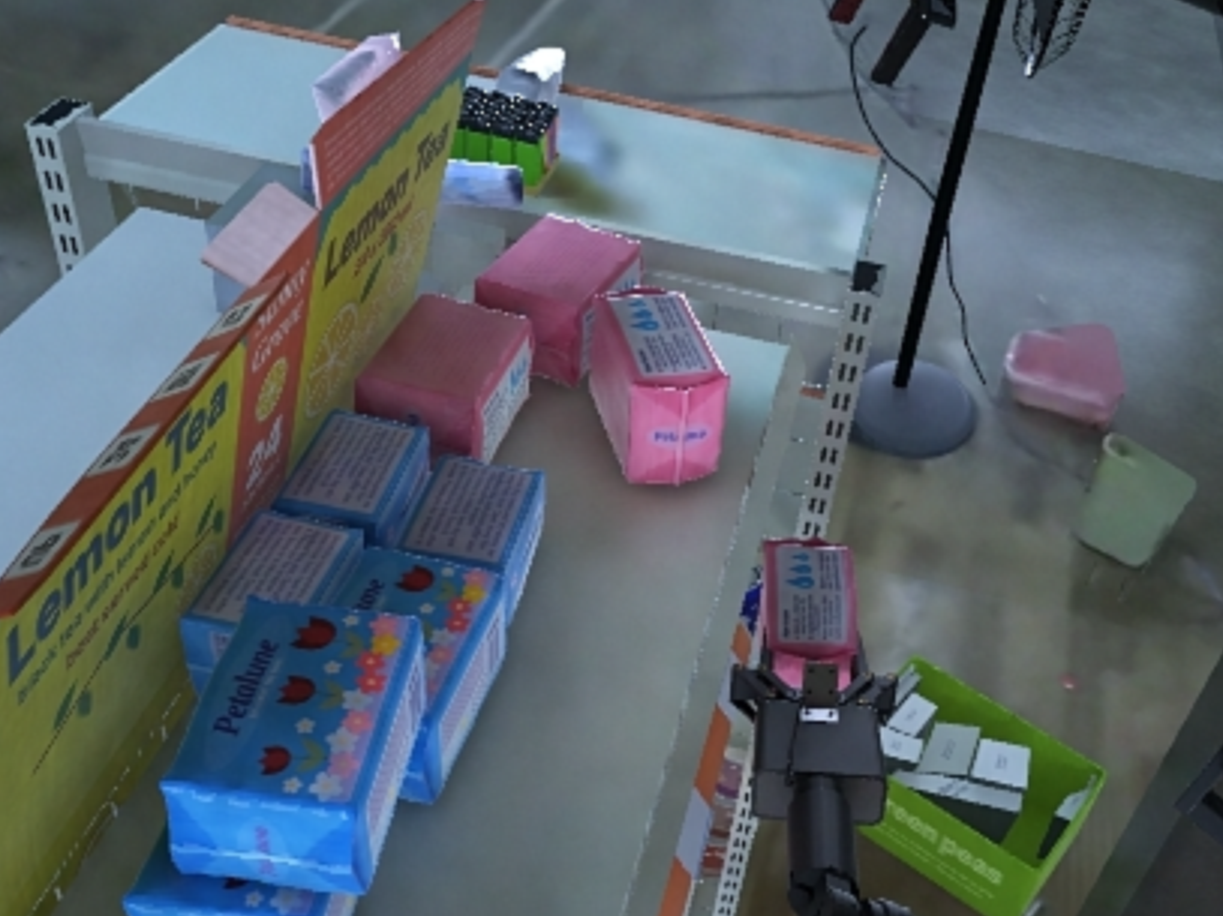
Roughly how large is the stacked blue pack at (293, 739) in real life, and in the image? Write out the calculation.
True size ≈ 15.1 cm
Endpoints: (273, 885), (312, 603)
Apparent size = √((312 − 273)² + (885 − 603)²) = 285 px
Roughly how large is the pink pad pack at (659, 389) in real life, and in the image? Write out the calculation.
True size ≈ 16.4 cm
Endpoints: (659, 288), (659, 483)
Apparent size = 483 − 288 = 195 px
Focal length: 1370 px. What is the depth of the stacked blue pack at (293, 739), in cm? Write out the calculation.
Distance from the camera = focal length × true size / apparent size = 1370 × 15.1 / 285 = 72.6 cm
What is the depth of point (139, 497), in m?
0.702
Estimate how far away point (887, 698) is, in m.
1.099
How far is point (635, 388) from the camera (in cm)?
103.0
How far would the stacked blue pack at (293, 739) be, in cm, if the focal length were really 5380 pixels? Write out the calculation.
Distance from the camera = focal length × true size / apparent size = 5380 × 15.1 / 285 = 285.0 cm
